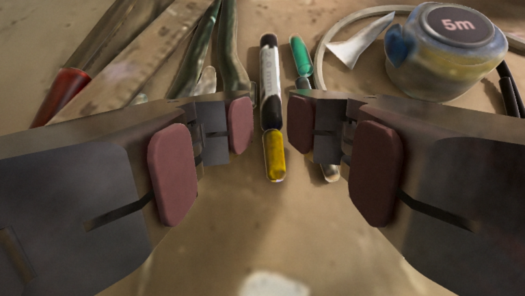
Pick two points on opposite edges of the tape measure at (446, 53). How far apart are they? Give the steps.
Physical size: about 10.3 cm
Opposite edges: (384, 42), (507, 64)
Size in the image = sqrt((507 - 384)^2 + (64 - 42)^2) = 125 px
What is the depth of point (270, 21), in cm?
23.8
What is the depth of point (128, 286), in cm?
12.8
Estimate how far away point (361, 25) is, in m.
0.231
